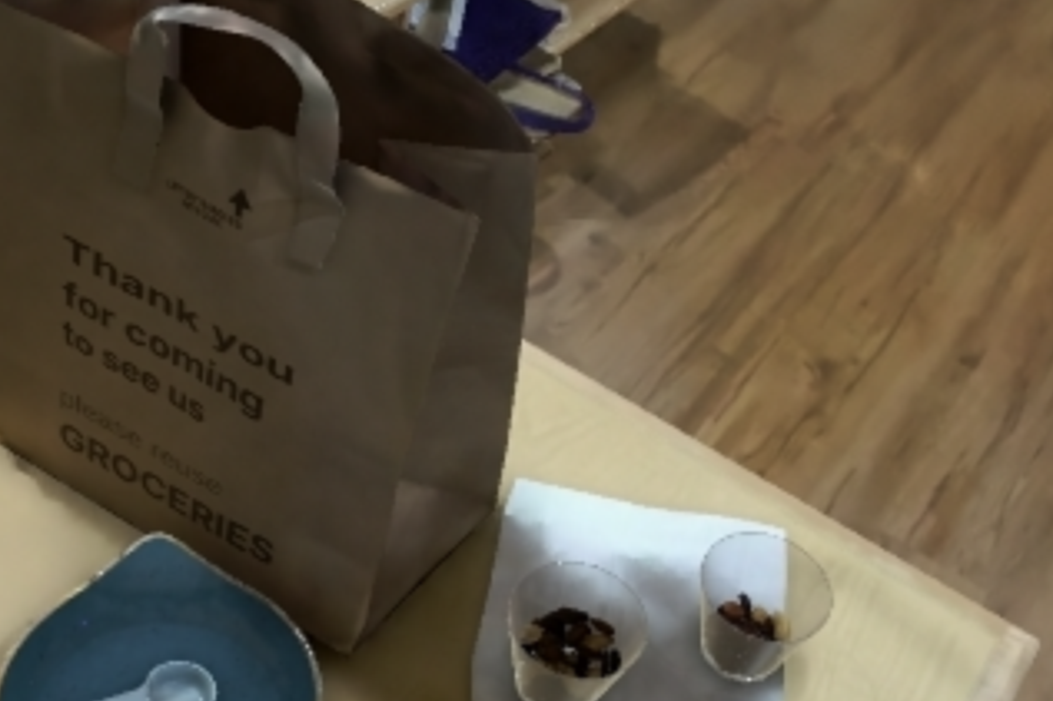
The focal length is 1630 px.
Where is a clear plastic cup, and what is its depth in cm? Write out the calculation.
Pixel: (536, 589)
Edge pixels: (515, 684), (620, 578)
Apparent size = sqrt((620 - 515)**2 + (684 - 578)**2) = 149 px
Actual size ~ 9.3 cm
Depth = focal length * actual size / apparent size = 1630 * 9.3 / 149 = 101.7 cm
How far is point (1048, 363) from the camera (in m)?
2.645
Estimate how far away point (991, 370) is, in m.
2.601
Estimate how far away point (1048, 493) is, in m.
2.414
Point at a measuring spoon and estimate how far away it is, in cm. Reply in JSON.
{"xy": [181, 696], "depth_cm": 97.4}
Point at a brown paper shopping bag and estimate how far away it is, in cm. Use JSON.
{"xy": [247, 204], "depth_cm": 87.2}
